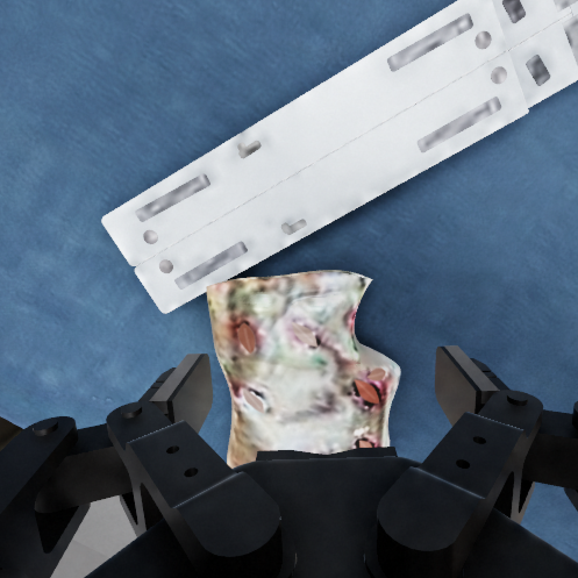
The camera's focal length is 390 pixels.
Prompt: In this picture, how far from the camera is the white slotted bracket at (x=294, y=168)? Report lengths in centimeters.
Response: 19.2 cm

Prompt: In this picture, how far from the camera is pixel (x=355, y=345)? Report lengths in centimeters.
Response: 21.1 cm

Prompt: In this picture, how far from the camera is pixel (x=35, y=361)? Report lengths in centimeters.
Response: 25.3 cm

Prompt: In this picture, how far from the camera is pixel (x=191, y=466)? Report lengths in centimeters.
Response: 7.5 cm

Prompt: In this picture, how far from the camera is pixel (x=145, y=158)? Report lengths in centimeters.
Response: 21.5 cm

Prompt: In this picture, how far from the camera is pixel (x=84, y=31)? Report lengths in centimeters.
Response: 20.2 cm

